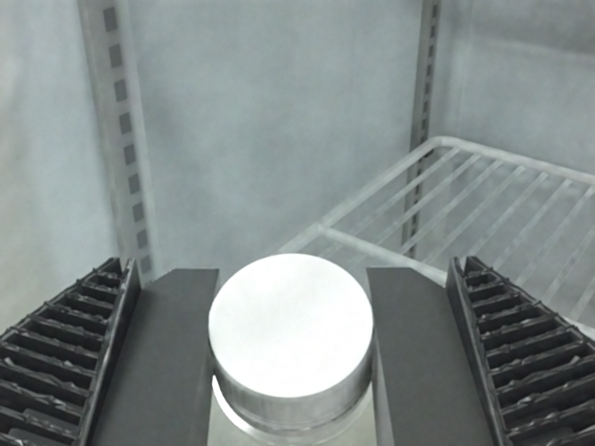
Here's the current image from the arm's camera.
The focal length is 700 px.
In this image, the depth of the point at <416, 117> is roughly 51.1 cm.
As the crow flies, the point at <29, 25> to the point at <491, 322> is 19.5 cm.
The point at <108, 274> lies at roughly 12.4 cm from the camera.
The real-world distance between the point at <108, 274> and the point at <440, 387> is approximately 6.0 cm.
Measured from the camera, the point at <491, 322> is 11.6 cm away.
